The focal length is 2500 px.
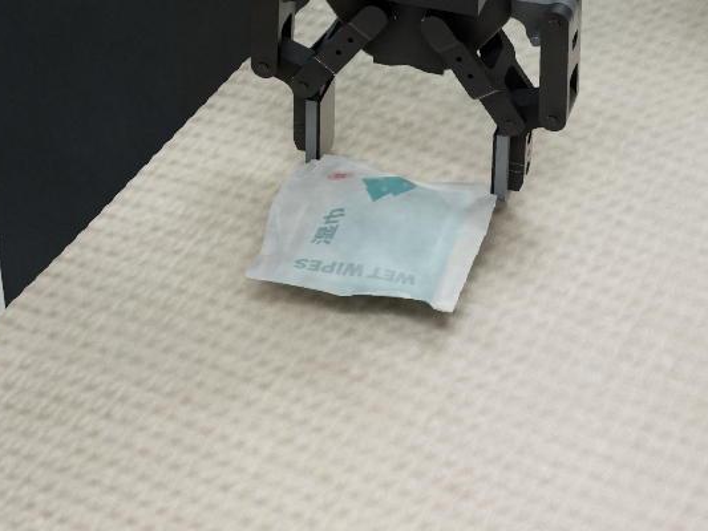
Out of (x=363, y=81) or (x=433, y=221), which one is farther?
(x=363, y=81)

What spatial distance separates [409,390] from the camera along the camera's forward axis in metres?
1.015

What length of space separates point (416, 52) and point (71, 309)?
0.182m

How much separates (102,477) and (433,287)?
0.527ft

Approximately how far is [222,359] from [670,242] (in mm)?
206

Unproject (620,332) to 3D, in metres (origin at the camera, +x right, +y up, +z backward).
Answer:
(0.111, -0.028, -1.042)

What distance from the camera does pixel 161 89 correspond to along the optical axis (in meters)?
1.329

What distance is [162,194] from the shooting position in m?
1.119

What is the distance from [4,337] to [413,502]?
196 millimetres

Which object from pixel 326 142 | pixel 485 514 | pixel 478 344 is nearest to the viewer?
pixel 485 514

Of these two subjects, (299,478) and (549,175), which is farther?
(549,175)

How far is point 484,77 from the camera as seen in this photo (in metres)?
1.049

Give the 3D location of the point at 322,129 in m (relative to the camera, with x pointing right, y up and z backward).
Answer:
(-0.014, 0.060, -1.103)

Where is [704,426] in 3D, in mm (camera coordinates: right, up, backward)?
(139, -64, -996)

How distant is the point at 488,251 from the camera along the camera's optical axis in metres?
1.085

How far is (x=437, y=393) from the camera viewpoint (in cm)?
101.3

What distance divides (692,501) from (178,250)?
260 millimetres

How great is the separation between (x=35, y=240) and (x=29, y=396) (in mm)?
451

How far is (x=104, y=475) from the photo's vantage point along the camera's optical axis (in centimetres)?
97.8

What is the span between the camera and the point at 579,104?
117.0 centimetres

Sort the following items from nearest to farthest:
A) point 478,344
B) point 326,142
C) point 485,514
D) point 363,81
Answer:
point 485,514 → point 478,344 → point 326,142 → point 363,81

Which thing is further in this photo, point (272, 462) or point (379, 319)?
point (379, 319)

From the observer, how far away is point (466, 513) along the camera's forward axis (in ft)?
3.148
